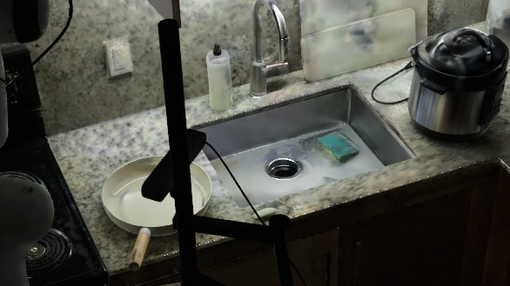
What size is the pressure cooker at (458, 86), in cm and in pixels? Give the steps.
Actual size ≈ 30.8 cm
Endpoints: (458, 27), (458, 142)
Size in the image = 142 - 27 = 115 px
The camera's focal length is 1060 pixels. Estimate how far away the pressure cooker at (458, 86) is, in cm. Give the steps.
Depth = focal length · actual size / size in the image = 1060 · 30.8 / 115 = 283.9 cm
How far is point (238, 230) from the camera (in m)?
1.750
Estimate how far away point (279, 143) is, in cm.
316.7
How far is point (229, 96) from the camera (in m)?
3.053
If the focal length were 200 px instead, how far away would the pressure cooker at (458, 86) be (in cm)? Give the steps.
Depth = focal length · actual size / size in the image = 200 · 30.8 / 115 = 53.6 cm
